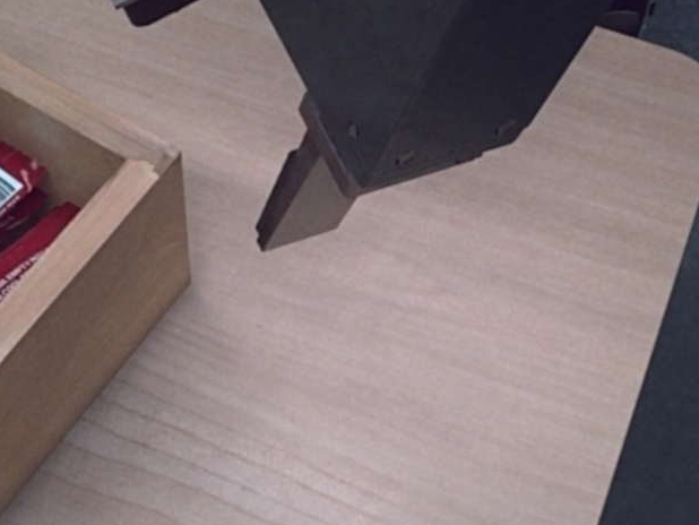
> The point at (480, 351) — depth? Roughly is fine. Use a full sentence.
The camera's distance to the point at (480, 351) comes out to 22 inches.
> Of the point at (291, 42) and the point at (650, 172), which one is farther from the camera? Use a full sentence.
In this photo, of the point at (650, 172) and the point at (291, 42), the more distant one is the point at (650, 172).
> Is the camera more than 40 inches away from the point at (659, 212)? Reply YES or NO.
NO.
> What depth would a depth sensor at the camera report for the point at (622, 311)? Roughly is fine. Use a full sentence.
Relative to the camera, the point at (622, 311) sits at a depth of 22 inches.
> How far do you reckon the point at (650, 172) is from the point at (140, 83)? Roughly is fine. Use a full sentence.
The direct distance between the point at (650, 172) and the point at (140, 83) works out to 7 inches.
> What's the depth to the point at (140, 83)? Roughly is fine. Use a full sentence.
From the look of it, the point at (140, 83) is 24 inches from the camera.
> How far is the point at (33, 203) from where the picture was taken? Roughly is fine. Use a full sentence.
The distance from the camera to the point at (33, 203) is 21 inches.
